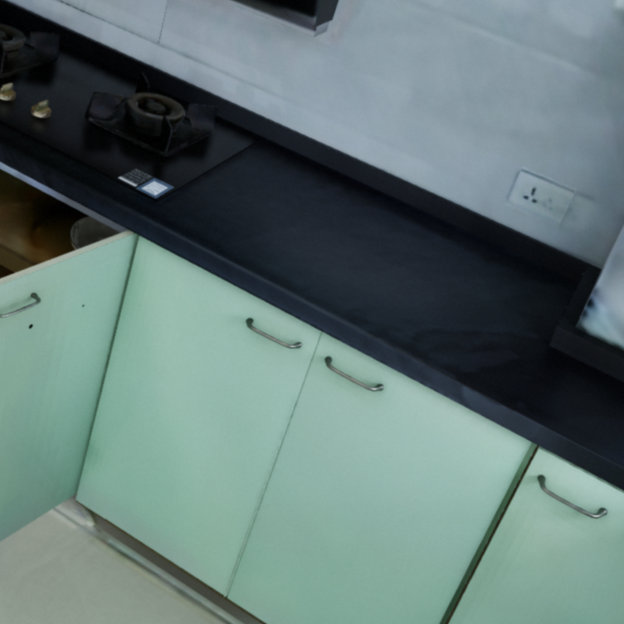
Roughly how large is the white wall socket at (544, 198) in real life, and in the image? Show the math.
Actual size ≈ 11.1 cm
Edges: (513, 185), (567, 208)
Size in pixels = √((567 - 513)² + (208 - 185)²) = 59 px
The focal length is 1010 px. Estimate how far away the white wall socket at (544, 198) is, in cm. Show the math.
Distance from the camera = focal length · actual size / size in pixels = 1010 · 11.1 / 59 = 190.0 cm
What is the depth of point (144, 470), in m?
2.046
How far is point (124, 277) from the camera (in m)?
1.913
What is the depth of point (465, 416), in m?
1.650
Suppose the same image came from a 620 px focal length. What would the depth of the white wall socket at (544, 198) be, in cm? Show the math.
Distance from the camera = focal length · actual size / size in pixels = 620 · 11.1 / 59 = 116.6 cm
